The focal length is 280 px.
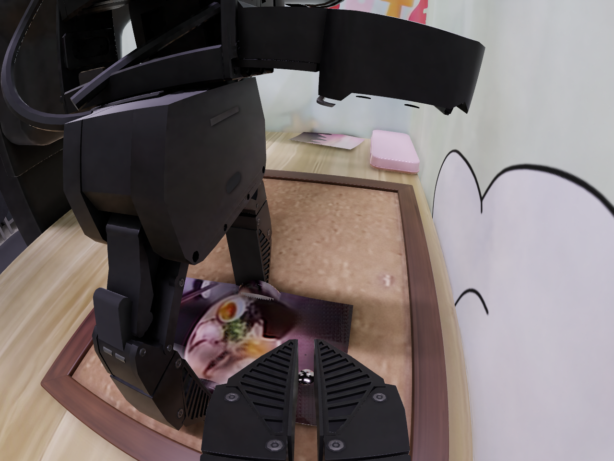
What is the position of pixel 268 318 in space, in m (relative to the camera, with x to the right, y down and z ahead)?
(-0.029, 0.066, 0.200)

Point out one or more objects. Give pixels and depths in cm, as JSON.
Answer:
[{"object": "pink pencil case", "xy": [402, 153], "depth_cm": 48.1}]

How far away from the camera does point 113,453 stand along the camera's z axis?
0.112 metres

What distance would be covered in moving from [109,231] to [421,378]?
19.2cm

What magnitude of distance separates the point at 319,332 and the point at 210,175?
0.475 ft

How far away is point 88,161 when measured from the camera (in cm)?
6.9

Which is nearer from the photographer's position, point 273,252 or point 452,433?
point 452,433

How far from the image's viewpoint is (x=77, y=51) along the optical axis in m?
0.083

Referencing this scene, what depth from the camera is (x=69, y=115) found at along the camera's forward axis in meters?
0.069

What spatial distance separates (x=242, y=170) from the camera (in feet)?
0.372

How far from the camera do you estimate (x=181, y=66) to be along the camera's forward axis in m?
0.072

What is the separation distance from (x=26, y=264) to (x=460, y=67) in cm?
49.9

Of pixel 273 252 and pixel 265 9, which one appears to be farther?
pixel 273 252

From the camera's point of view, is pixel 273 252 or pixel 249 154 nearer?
pixel 249 154

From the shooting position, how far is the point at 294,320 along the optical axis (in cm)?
19.9

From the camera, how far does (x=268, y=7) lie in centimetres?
6.1

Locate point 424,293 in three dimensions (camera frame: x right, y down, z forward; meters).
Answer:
(0.100, 0.054, 0.218)

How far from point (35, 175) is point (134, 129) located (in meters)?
0.489
